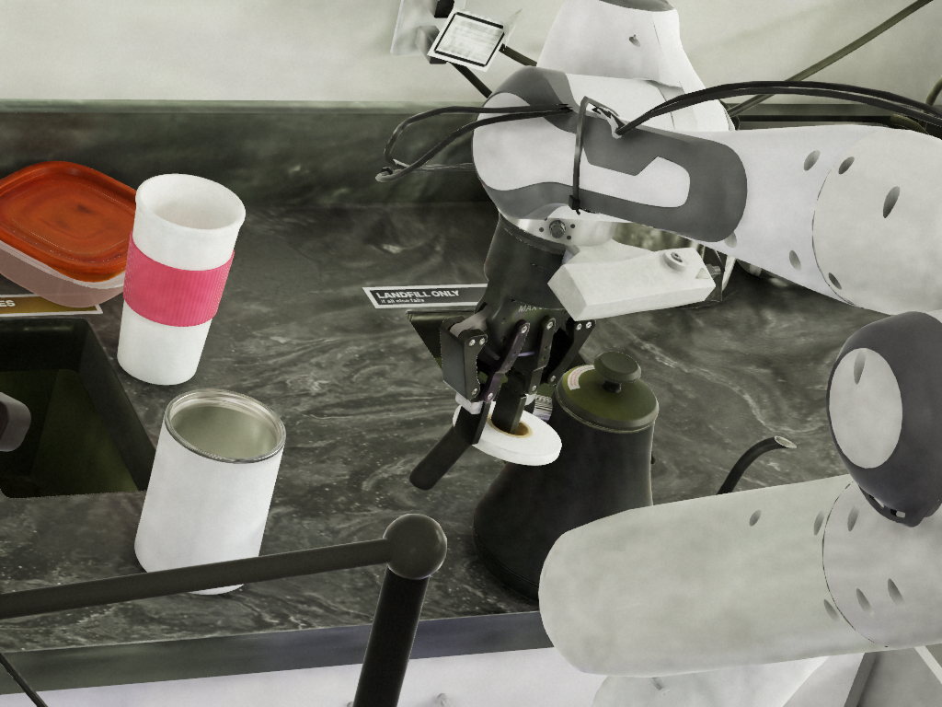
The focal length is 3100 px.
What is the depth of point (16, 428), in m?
1.780
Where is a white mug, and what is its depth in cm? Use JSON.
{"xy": [209, 502], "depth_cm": 230.7}
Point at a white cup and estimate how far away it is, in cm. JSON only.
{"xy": [168, 260], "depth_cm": 250.9}
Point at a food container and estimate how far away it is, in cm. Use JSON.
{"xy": [29, 271], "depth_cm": 263.2}
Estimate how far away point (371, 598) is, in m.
2.404
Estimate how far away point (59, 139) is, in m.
2.745
